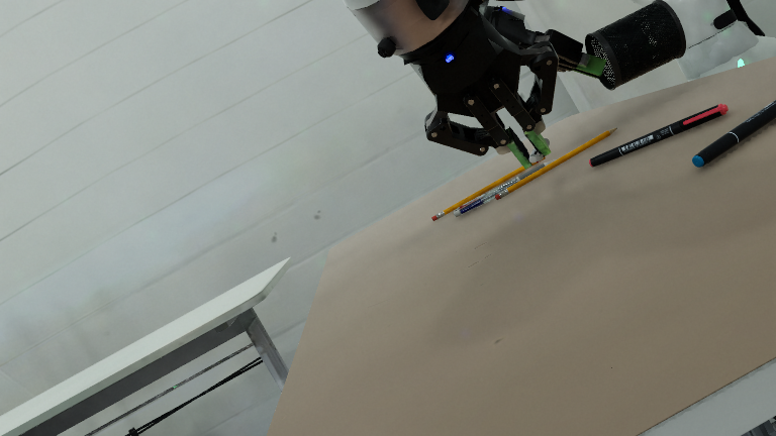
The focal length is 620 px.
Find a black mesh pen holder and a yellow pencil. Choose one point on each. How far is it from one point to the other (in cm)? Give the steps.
Black mesh pen holder: at (624, 32), depth ≈ 79.4 cm
Yellow pencil: at (506, 192), depth ≈ 75.3 cm
Offset in the image plane ≈ 26.1 cm
Depth offset = 79.4 - 75.3 = 4.1 cm
Total distance = sqrt(offset in the image plane^2 + depth offset^2) = sqrt(26.1^2 + 4.1^2) = 26.4 cm
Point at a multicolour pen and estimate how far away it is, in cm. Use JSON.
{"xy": [487, 198], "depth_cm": 77.8}
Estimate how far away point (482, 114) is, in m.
0.540
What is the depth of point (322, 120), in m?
2.358
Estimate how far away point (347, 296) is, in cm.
67.1
